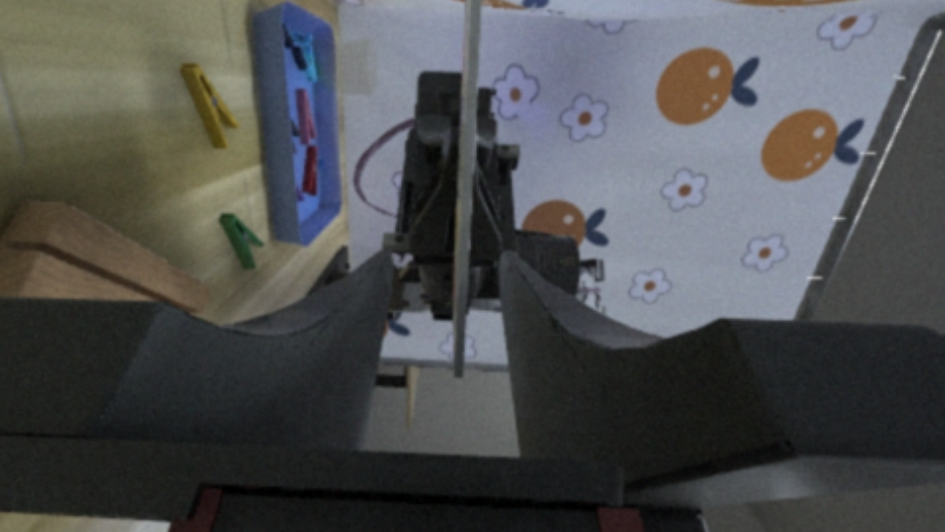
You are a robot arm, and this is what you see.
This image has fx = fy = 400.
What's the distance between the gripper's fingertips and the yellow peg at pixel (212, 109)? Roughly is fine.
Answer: Around 29 centimeters.
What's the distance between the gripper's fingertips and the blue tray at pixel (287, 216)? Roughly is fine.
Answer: Around 37 centimeters.
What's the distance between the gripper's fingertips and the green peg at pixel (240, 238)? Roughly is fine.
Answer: Around 31 centimeters.
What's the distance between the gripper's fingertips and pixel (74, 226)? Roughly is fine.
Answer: Around 20 centimeters.
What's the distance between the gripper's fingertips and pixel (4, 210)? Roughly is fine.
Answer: Around 22 centimeters.
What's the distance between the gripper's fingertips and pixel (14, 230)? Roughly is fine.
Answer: Around 21 centimeters.
